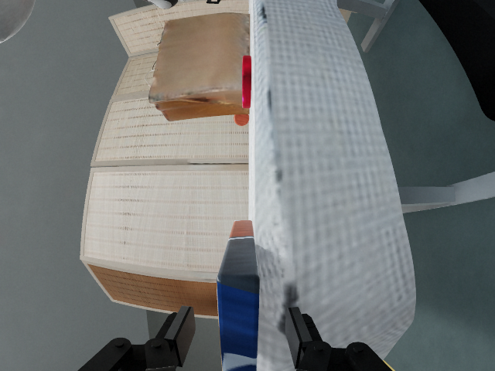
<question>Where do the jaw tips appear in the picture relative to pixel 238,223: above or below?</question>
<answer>below</answer>
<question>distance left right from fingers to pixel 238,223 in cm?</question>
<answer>left by 0.5 centimeters</answer>
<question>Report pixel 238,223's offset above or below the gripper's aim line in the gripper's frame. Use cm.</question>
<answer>up by 4.3 centimeters</answer>
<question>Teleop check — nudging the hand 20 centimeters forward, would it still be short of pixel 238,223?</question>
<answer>no</answer>
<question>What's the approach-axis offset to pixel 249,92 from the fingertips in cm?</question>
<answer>19.1 centimeters</answer>
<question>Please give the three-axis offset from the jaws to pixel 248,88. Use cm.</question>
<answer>right by 0.7 centimeters, then up by 22.7 centimeters, then forward by 18.7 centimeters</answer>
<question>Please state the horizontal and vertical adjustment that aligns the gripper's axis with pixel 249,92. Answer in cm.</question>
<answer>right by 0.8 centimeters, then up by 22.2 centimeters</answer>
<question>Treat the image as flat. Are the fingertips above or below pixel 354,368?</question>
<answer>above</answer>
